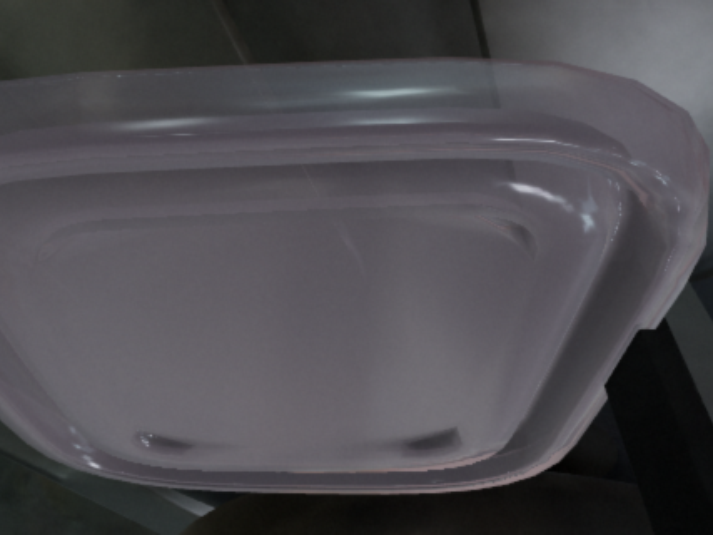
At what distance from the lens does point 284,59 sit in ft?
0.360

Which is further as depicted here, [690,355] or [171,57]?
[171,57]

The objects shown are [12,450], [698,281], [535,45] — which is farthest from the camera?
[12,450]

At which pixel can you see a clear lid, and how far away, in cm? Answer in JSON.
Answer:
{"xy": [60, 256], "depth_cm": 7.0}

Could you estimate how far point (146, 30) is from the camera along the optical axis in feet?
0.347

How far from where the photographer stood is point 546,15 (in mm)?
98

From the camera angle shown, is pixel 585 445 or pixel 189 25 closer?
pixel 189 25

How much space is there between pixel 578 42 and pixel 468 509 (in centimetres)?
9.7

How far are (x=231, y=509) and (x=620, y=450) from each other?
0.394 ft

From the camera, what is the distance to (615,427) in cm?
20.5

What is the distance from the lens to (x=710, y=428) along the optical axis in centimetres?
6.8

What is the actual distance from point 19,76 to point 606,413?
6.08 inches

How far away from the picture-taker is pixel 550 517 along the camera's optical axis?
15.3 centimetres

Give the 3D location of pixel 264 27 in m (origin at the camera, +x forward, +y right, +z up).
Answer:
(0.105, -0.013, 0.034)

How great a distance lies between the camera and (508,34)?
0.101 metres

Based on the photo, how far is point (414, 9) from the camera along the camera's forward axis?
3.94 inches

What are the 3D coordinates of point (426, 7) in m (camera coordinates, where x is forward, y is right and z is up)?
(0.100, 0.009, 0.035)
